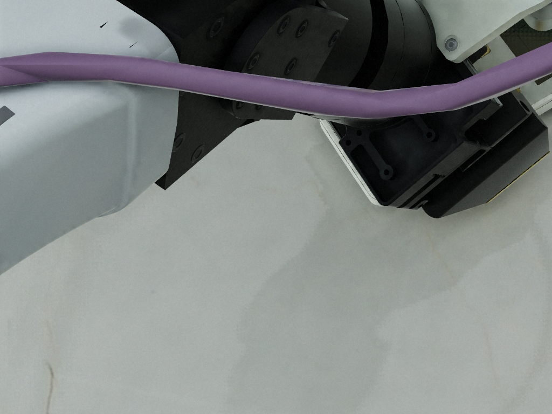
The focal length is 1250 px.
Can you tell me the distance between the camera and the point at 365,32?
42.5 cm

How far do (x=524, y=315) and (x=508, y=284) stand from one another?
0.050 feet

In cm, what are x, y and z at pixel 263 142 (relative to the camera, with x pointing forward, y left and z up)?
(58.5, 0.6, 3.0)

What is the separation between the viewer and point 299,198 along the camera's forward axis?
573 mm

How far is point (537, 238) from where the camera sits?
0.554 meters

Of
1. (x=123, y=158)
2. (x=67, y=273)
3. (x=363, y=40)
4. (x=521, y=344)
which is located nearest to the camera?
(x=123, y=158)

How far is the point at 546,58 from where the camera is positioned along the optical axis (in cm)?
29.8

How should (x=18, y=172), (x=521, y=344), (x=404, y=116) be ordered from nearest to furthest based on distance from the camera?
(x=18, y=172), (x=404, y=116), (x=521, y=344)

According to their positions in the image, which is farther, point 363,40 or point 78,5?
point 363,40

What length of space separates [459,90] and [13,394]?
32.5 centimetres

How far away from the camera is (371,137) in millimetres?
493

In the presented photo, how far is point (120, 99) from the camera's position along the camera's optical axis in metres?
0.298

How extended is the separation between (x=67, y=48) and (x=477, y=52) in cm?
23.0

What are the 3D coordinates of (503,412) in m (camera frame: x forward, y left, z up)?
(0.529, -0.097, -0.087)

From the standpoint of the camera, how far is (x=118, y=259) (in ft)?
1.882

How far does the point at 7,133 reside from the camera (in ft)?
0.923

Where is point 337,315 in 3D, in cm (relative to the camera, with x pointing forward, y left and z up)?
(55.2, -2.7, -4.8)

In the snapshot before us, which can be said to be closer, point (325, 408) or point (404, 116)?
point (404, 116)

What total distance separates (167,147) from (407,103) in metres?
0.068

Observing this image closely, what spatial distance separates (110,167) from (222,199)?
0.266 metres

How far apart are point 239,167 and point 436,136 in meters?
0.131

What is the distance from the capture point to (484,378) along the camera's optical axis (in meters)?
0.535

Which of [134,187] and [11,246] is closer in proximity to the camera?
[11,246]
